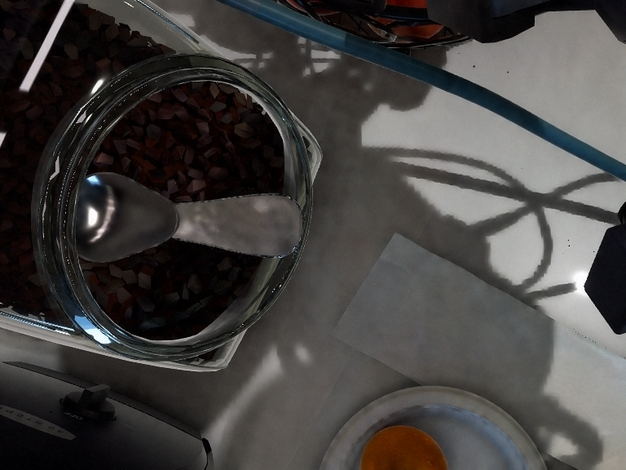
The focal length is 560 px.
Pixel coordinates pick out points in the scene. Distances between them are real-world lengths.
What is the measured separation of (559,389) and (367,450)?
5.39 inches

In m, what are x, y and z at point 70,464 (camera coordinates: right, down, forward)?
(-0.097, 0.092, 0.223)

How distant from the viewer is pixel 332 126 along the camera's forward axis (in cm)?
38.8

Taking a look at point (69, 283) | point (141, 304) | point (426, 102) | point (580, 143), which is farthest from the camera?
point (426, 102)

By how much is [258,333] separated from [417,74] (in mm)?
199

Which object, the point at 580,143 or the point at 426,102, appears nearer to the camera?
the point at 580,143

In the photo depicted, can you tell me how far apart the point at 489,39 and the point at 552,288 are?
23.5 centimetres

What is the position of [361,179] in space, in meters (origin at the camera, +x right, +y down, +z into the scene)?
(0.033, -0.039, 0.384)

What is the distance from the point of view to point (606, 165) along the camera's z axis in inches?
12.20

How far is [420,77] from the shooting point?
0.839ft

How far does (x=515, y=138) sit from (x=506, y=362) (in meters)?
0.154

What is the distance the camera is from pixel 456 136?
1.276ft

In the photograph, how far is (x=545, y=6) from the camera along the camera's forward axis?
0.721 feet

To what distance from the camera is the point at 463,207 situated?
15.08 inches

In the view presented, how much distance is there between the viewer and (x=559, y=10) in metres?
0.218

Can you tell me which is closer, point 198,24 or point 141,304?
point 141,304

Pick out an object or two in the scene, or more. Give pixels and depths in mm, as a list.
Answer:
- blue cable (318, 33): 233 mm
- metal scoop (110, 213): 285 mm

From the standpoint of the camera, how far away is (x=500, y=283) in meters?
0.377
